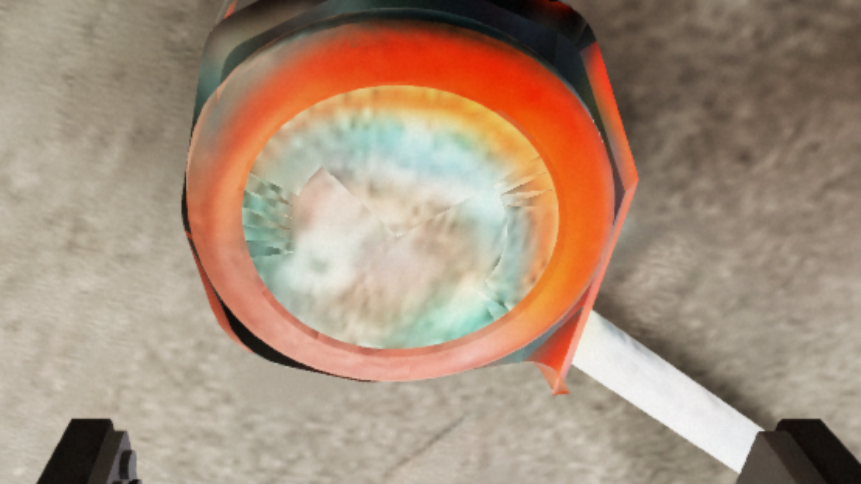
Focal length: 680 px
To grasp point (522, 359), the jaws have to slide right.
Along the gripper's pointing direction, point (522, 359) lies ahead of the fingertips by 0.4 in.
